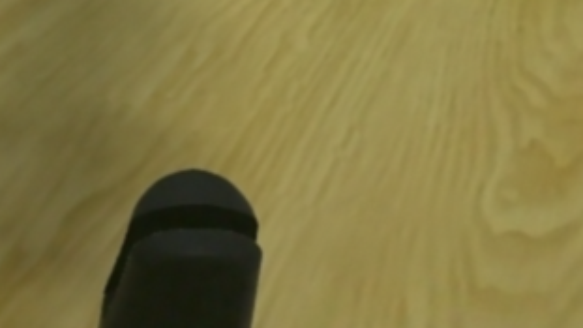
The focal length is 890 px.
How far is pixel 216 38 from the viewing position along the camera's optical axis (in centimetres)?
49.2

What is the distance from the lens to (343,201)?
0.412 metres

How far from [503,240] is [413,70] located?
12.3 centimetres

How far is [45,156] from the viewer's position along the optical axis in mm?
406

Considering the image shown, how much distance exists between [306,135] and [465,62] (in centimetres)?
11.7

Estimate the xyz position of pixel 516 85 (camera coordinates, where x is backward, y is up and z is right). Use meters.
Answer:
(-0.496, 0.043, 0.121)

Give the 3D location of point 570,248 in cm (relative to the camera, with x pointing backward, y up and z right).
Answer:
(-41.1, -3.6, 12.1)

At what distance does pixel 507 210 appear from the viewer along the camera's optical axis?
0.422 m

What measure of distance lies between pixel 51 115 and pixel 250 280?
1.074ft

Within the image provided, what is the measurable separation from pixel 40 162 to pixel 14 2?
5.29 inches

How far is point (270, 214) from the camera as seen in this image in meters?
0.399

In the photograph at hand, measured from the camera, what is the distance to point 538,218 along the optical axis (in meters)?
0.422

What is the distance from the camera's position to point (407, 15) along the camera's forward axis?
21.00 inches

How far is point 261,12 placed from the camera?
1.695 ft

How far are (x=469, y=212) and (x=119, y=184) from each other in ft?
0.521

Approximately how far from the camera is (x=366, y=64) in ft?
1.613

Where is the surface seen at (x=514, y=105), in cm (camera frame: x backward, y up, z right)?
(-48.2, 3.1, 11.6)
